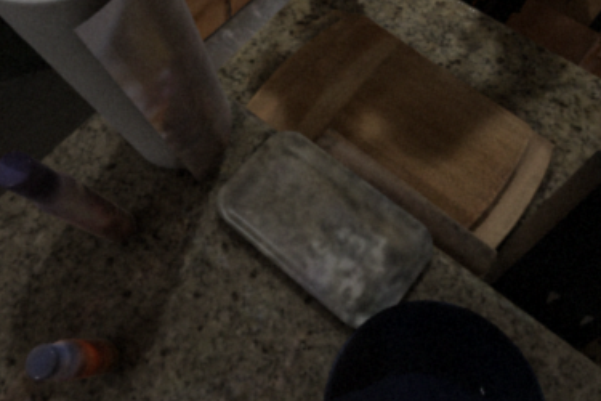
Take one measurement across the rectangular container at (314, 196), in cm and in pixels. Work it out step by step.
Actual span ≈ 25.3 cm
Edge pixels: (248, 158), (405, 291)
Apparent span = √((405 − 248)² + (291 − 158)²) = 206 px
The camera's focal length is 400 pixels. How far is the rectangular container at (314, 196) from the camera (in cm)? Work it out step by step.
Depth = focal length × actual span / apparent span = 400 × 25.3 / 206 = 49.1 cm
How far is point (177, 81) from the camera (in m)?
0.376
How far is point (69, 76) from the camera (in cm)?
34.9
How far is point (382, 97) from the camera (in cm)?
66.1
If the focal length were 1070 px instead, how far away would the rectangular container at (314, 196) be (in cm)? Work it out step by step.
Depth = focal length × actual span / apparent span = 1070 × 25.3 / 206 = 131.4 cm
